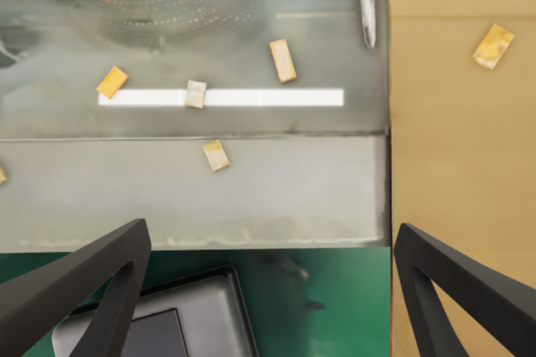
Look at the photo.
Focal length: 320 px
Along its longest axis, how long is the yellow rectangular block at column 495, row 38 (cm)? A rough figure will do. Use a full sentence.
Lengthwise, the yellow rectangular block at column 495, row 38 comes in at around 3cm.
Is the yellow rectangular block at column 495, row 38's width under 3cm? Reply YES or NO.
YES
